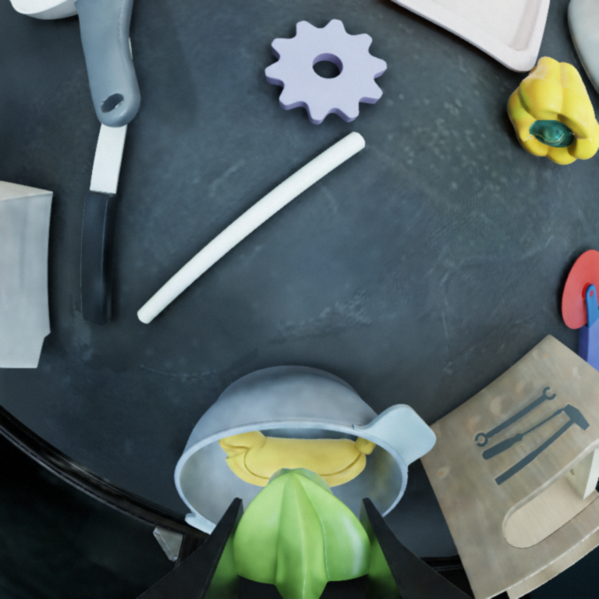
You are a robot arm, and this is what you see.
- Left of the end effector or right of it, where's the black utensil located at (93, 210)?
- Left, that's it.
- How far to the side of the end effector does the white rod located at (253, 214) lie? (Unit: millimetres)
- 22 mm to the left or so.
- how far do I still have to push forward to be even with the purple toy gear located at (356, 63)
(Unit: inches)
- Around 0.2 in to go.
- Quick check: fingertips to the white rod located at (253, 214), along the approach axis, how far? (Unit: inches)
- Roughly 1.2 in.
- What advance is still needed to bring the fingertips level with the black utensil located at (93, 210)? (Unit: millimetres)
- 22 mm.
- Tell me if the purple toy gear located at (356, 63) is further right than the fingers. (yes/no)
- Yes
